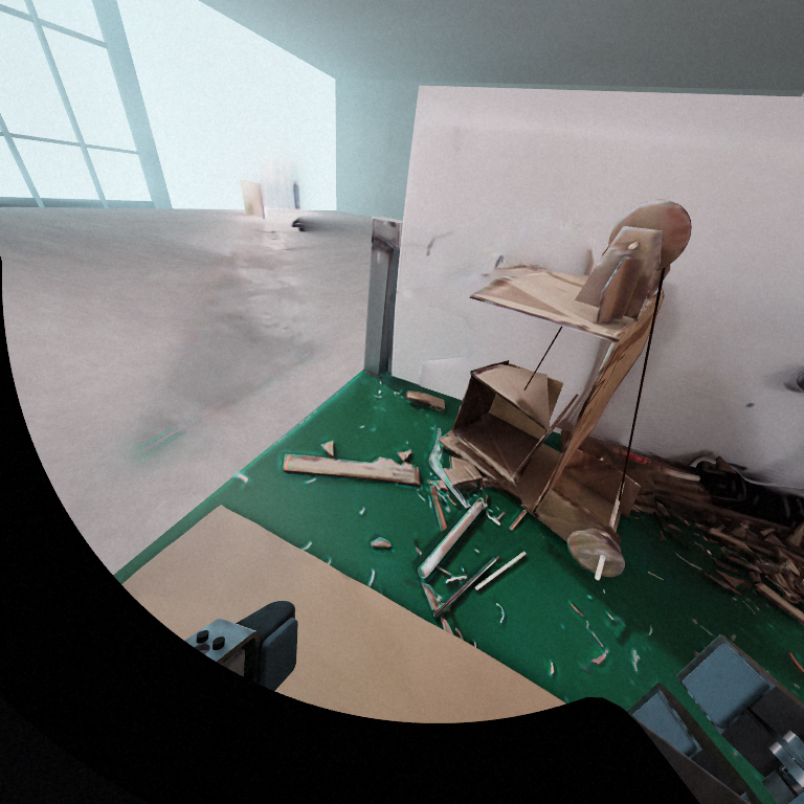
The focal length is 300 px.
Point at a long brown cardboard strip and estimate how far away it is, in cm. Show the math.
Location: (306, 463)
Edges: (283, 459), (418, 473)
Size in the image = √((418 − 283)² + (473 − 459)²) = 136 px
True size ≈ 18.8 cm
Depth = focal length × true size ÷ size in the image = 300 × 18.8 ÷ 136 = 41.5 cm
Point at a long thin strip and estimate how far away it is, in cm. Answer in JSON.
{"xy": [426, 571], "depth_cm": 31.4}
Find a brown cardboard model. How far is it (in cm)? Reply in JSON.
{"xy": [592, 497], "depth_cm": 42.2}
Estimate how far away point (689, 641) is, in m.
0.298
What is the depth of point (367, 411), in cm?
54.1
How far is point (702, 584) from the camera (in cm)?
34.8
